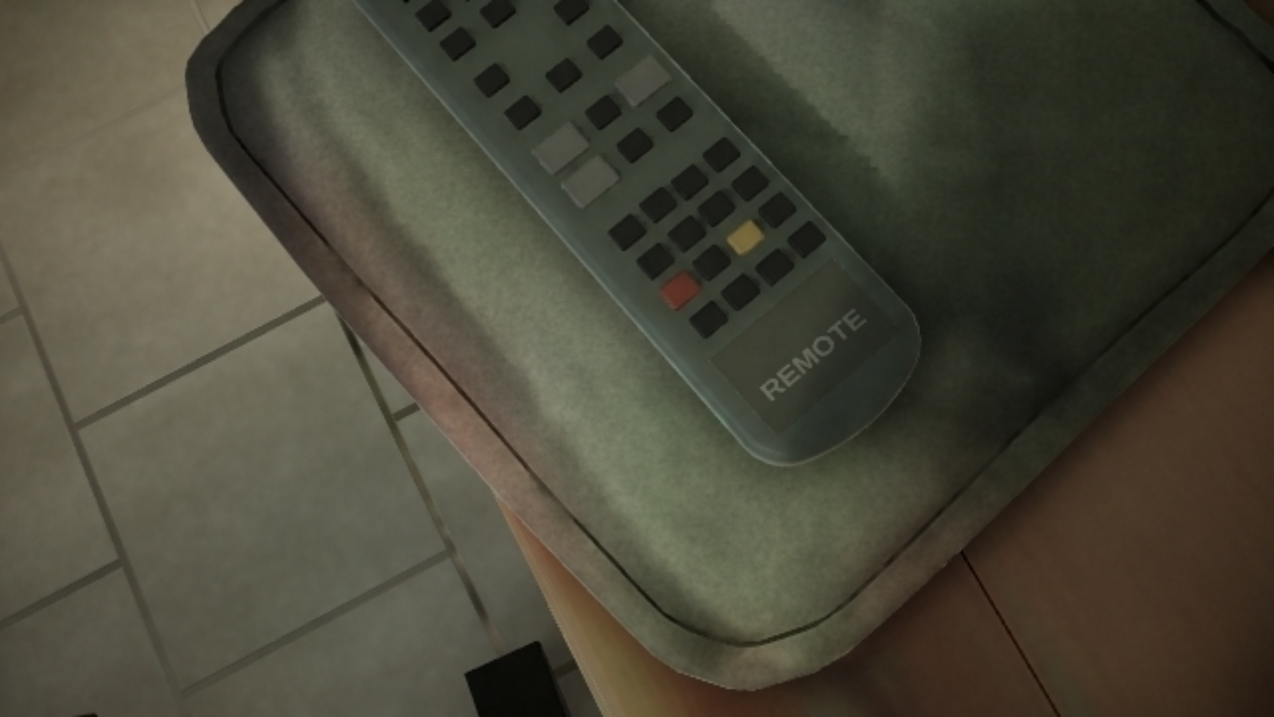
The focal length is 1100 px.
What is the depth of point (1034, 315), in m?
0.246
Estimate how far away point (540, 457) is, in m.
0.247
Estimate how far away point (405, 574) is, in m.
1.123
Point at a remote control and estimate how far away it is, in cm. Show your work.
Position in the image: (634, 220)
Opposite edges: (570, 248), (724, 113)
Size in the image = sqrt((724 - 570)**2 + (248 - 113)**2) = 205 px
Real size ~ 4.5 cm
Depth = focal length * real size / size in the image = 1100 * 4.5 / 205 = 24.1 cm
